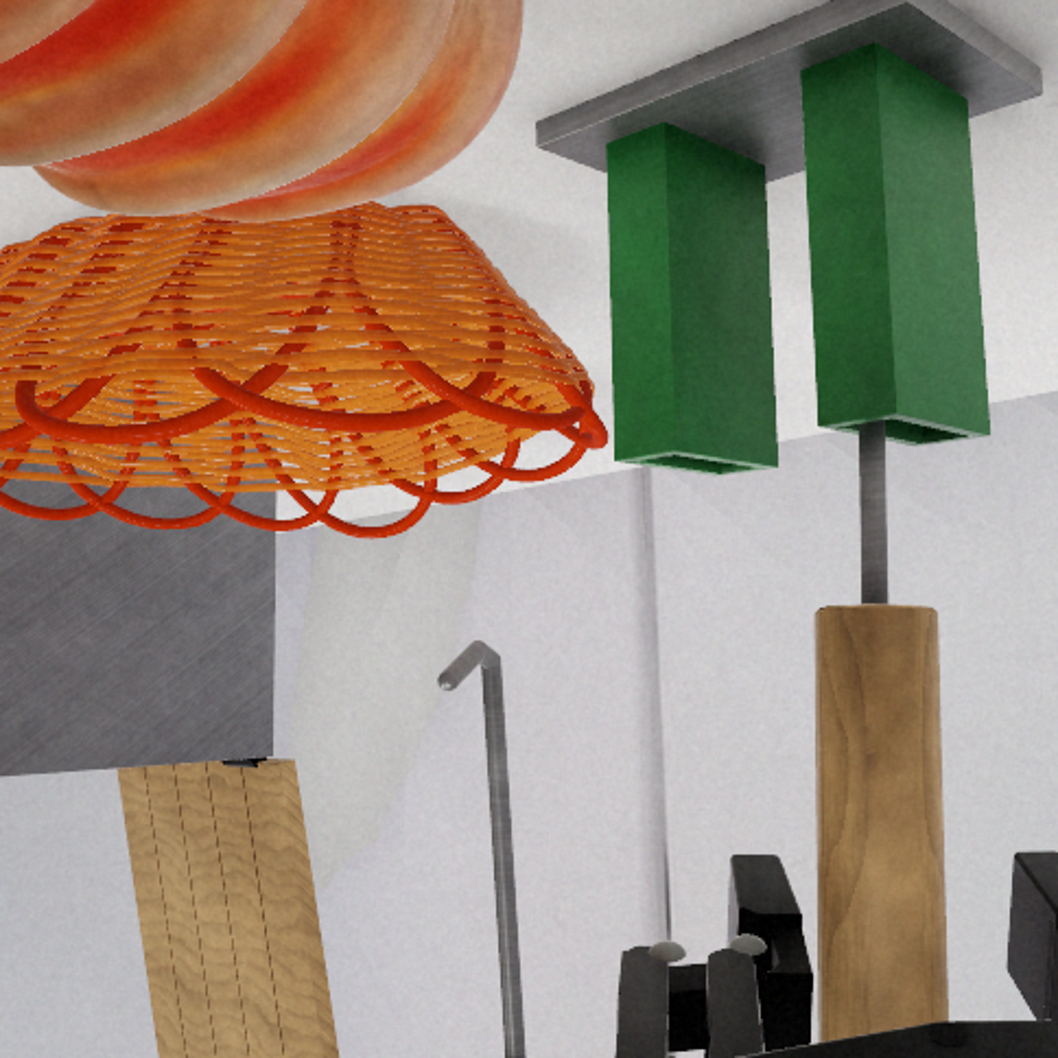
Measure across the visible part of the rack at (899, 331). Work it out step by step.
Real span ~ 6.3 cm
Edges: (768, 26), (867, 421)
Apparent span = sqrt((867 - 768)**2 + (421 - 26)**2) = 407 px
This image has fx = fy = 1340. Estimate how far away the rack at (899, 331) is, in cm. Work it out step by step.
Depth = focal length * real span / apparent span = 1340 * 6.3 / 407 = 20.7 cm
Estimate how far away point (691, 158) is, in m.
0.233
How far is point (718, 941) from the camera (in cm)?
60.2
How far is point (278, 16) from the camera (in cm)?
11.4
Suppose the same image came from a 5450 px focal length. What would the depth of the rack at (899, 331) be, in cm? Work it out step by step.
Depth = focal length * real span / apparent span = 5450 * 6.3 / 407 = 84.4 cm
